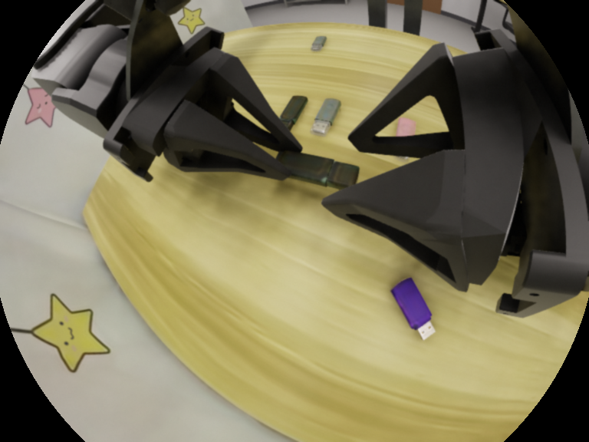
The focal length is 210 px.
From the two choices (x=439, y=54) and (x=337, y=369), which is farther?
(x=337, y=369)

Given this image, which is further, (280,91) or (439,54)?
(280,91)

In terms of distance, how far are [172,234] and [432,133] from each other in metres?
0.25

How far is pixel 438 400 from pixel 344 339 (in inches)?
4.25

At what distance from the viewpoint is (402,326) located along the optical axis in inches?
5.12

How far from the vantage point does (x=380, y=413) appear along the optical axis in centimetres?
10.8

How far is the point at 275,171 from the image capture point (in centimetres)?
12.5

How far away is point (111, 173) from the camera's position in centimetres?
30.0

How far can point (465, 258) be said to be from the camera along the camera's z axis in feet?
0.12

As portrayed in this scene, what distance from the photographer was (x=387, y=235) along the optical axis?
0.288ft

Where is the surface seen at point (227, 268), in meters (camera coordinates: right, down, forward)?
(-0.060, 0.042, 0.178)

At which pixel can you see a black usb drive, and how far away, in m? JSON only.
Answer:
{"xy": [315, 166], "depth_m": 0.130}

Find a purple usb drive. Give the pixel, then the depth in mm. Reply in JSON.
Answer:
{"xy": [417, 318], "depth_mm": 122}

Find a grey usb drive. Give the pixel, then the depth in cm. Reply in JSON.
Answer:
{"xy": [327, 107], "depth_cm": 19.9}

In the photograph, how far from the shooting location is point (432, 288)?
0.13 metres

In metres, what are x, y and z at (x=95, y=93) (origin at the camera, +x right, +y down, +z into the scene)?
(-0.111, -0.071, 0.063)

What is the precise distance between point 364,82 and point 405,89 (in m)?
0.19

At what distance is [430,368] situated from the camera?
111 millimetres

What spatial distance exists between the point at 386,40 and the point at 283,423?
0.53m

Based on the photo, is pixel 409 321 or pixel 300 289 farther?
pixel 300 289
